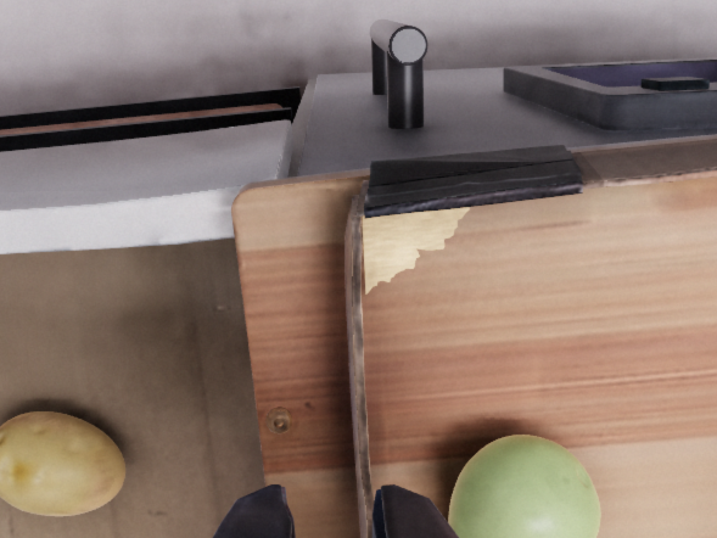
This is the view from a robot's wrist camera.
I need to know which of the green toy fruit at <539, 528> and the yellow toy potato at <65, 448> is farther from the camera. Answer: yellow toy potato
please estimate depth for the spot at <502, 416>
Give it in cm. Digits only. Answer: 27.5
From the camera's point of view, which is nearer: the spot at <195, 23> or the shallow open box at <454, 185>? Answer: shallow open box at <454, 185>
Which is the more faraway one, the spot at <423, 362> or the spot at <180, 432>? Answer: spot at <180, 432>
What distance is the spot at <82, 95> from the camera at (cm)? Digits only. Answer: 77.5
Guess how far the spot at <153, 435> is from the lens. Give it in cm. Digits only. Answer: 37.9
